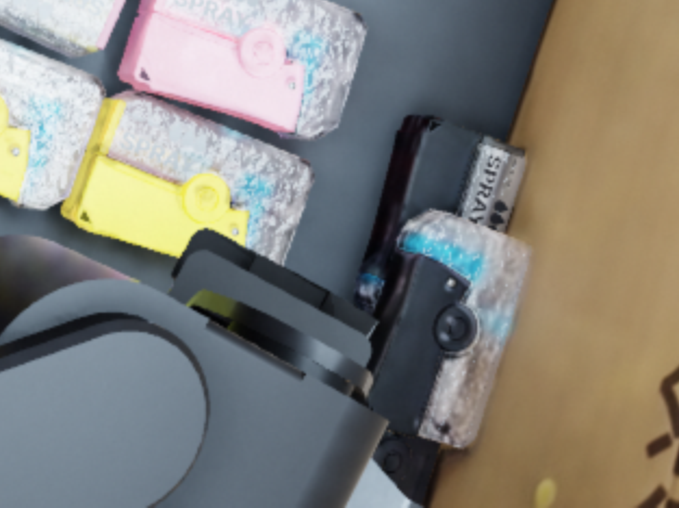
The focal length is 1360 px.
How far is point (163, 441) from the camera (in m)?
0.282
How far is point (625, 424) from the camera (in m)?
0.486
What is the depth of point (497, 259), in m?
0.560
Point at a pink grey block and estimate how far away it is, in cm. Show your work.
Position in the image: (174, 48)
Opposite edges: (139, 11), (350, 80)
Apparent span = sqrt((350 - 139)^2 + (80 - 11)^2) = 222 px
Physical span ≈ 9.2 cm
Depth = focal length * physical span / apparent span = 1360 * 9.2 / 222 = 56.4 cm
